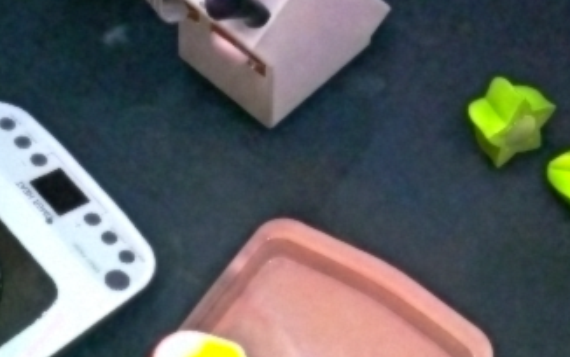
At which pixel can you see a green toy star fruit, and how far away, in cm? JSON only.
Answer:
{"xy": [518, 114], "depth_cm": 75.1}

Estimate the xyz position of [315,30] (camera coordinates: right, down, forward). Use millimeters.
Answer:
(17, -82, 735)

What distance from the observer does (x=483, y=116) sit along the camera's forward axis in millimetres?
760

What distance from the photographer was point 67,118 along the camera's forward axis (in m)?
0.78

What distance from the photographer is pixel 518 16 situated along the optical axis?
0.84 meters

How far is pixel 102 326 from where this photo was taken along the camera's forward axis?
70.6 cm

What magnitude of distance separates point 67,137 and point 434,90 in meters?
0.22

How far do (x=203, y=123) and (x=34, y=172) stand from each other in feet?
0.35

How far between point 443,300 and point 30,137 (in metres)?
0.24

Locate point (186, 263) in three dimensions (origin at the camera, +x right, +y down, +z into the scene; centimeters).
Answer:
(-5.4, 4.6, 73.7)

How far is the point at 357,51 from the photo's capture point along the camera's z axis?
0.80 metres

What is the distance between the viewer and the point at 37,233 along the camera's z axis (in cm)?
70.2

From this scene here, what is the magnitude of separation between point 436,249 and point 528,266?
54mm

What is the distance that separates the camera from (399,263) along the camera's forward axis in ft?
2.44

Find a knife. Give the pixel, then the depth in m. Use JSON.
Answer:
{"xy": [222, 0], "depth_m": 0.631}

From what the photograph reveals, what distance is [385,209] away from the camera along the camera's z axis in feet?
2.50
